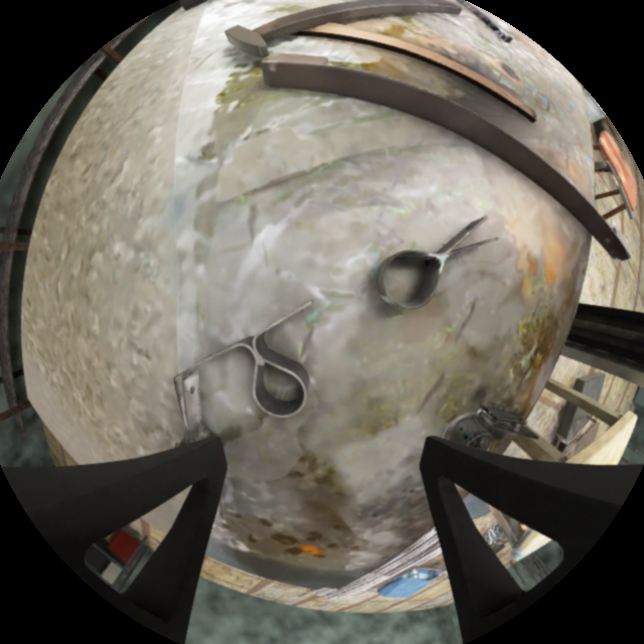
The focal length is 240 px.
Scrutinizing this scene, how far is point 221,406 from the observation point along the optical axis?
185 millimetres

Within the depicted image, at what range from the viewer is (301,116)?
148 mm

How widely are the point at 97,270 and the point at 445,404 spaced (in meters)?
0.361

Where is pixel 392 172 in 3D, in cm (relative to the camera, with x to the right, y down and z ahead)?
(5.4, -11.3, 15.4)

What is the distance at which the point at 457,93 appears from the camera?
135mm

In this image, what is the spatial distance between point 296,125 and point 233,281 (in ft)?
0.450

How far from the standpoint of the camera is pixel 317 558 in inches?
8.66

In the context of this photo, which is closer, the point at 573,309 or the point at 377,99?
the point at 377,99

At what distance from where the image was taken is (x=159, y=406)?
190 mm

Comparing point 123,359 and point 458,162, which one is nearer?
point 458,162

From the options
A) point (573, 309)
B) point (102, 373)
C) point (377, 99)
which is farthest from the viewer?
point (102, 373)

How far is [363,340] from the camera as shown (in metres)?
0.173

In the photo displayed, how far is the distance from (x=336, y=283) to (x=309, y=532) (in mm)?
278

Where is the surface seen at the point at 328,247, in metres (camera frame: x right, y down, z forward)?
(0.005, -0.052, 0.164)

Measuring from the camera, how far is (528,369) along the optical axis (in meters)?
0.172

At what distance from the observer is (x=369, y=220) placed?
0.527 ft

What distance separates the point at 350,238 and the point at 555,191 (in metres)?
0.227
